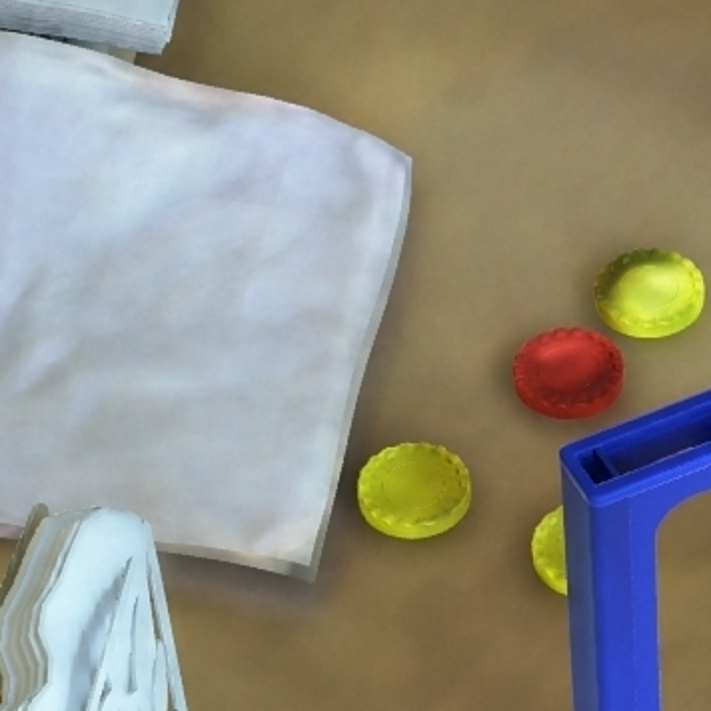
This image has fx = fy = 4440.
distance from the yellow disc near (416, 508) to pixel (404, 610):
0.03 m.
further back: pixel (596, 540) or pixel (48, 306):
Pixel (48, 306).
pixel (404, 610) depth (from camera):
1.20 m.
